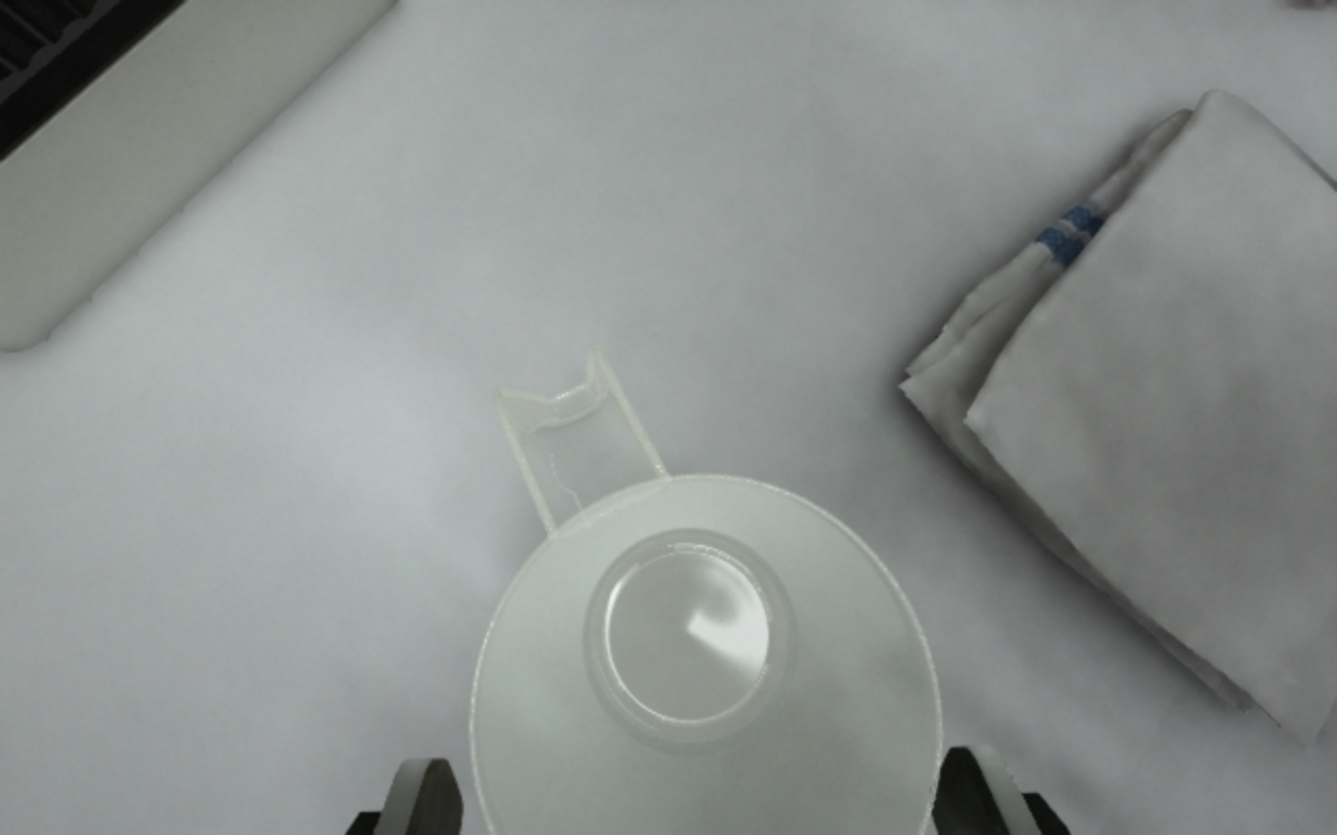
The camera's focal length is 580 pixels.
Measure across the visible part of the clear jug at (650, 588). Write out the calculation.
Real span ≈ 7.4 cm
Edge pixels: (505, 588), (901, 588)
Span in the image = 901 - 505 = 396 px
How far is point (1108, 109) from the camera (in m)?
0.225
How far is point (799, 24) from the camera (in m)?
0.234
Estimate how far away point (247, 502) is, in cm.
19.3
